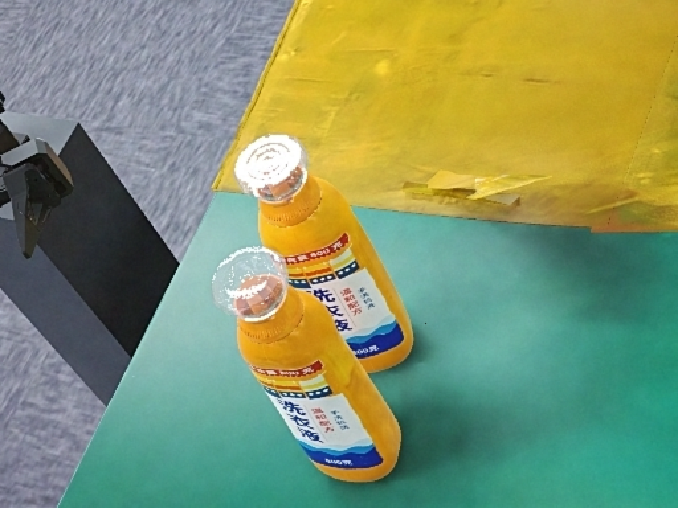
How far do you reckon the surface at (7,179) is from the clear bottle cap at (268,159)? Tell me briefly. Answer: 0.7ft
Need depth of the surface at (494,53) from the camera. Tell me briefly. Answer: Approximately 5.5ft.
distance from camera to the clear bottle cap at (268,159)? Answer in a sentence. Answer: I'd estimate 4.2ft.
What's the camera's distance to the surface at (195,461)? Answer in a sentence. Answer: Its depth is about 4.9ft.
